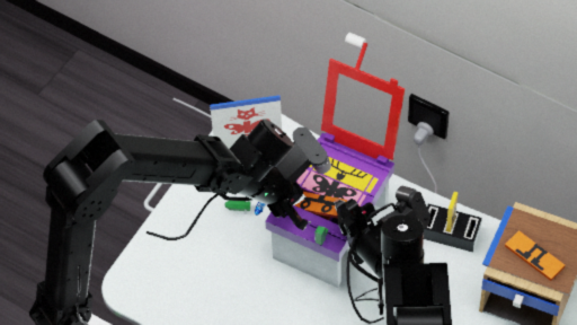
Range to the yellow rectangular tile at 344,176? Give it in metres.

approximately 2.72 m

Report the depth value at the craft station at 355,146. Give it in metres.

approximately 2.74 m

Tell me how far it is between the yellow rectangular tile at 344,176 and the craft station at 355,146. Give it in metres.

approximately 0.06 m

Seen from the camera, which is farther off, the spot at pixel 447,134 or the orange rectangular tile at 534,257?

the spot at pixel 447,134

depth of the spot at pixel 505,166 relative to the spot at pixel 317,224, how much more
Give it in metres.

approximately 0.64 m

